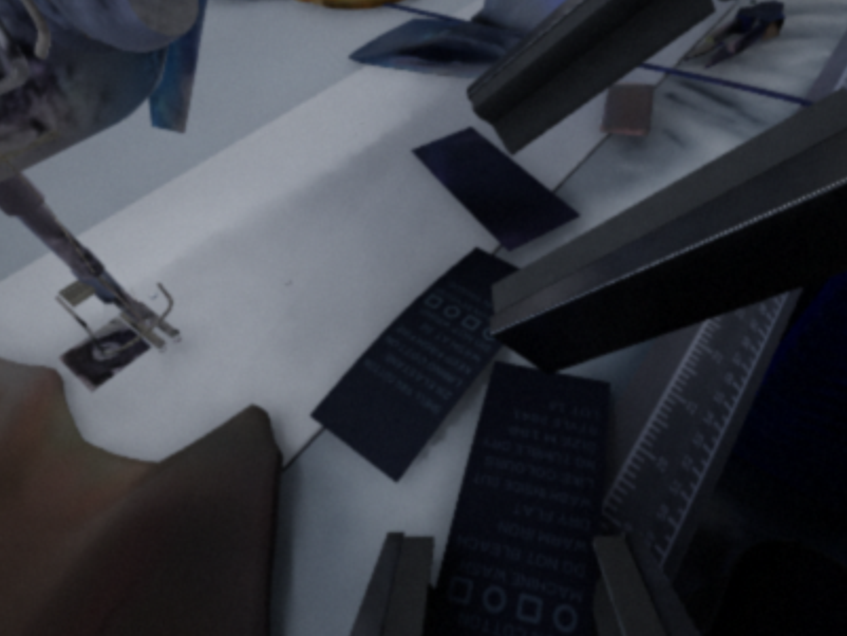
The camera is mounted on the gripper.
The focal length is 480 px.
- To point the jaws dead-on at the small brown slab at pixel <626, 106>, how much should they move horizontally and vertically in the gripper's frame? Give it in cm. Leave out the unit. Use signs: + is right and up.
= (7.4, 14.0)
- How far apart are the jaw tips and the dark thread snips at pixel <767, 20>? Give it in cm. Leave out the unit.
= 36.3
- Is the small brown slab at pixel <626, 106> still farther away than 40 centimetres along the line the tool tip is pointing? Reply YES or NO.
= NO
